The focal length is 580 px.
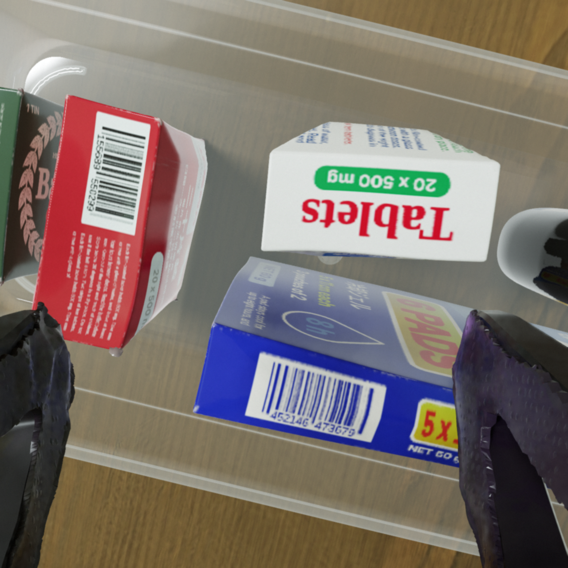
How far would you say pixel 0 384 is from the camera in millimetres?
69

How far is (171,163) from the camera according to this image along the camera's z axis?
16.9cm

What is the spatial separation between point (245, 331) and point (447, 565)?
192 mm

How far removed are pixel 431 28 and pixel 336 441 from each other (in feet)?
0.571

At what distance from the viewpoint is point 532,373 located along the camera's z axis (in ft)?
0.204

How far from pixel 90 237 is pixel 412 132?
9.4 cm

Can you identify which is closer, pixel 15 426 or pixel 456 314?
pixel 15 426

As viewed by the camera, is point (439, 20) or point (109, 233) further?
point (439, 20)

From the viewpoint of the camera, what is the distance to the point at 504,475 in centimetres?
7.6

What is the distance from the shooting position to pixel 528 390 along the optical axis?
0.064m

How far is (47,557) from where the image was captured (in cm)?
28.1

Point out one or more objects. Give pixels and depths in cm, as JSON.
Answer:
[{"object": "blue box", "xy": [388, 400], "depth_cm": 15.1}, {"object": "white box", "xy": [309, 191], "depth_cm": 12.7}]

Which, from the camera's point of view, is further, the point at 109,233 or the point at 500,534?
the point at 109,233

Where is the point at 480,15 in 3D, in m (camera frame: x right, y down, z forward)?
(0.080, -0.109, 0.235)

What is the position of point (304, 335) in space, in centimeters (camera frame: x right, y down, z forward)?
(0.6, 1.5, 16.5)

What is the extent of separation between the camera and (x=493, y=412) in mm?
75

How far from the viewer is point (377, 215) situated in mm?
127

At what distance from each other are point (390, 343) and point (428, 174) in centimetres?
6.8
